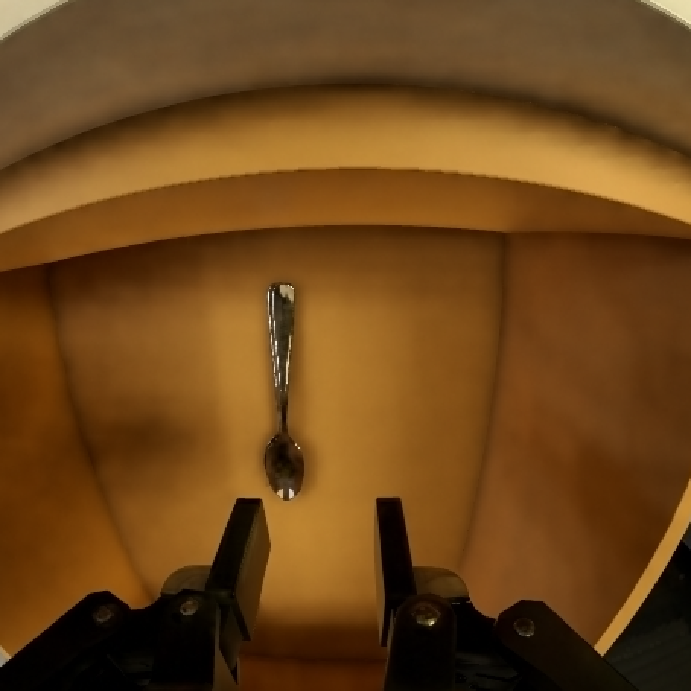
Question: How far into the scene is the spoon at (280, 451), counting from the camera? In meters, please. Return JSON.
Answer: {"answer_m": 0.279}

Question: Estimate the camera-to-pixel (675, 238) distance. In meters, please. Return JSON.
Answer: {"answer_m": 0.092}

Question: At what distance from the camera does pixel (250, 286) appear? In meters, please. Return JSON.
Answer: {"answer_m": 0.255}

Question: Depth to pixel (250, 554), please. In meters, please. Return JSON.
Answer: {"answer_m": 0.083}

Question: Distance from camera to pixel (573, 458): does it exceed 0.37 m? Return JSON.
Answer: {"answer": false}

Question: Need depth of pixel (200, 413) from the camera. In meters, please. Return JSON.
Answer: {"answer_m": 0.279}

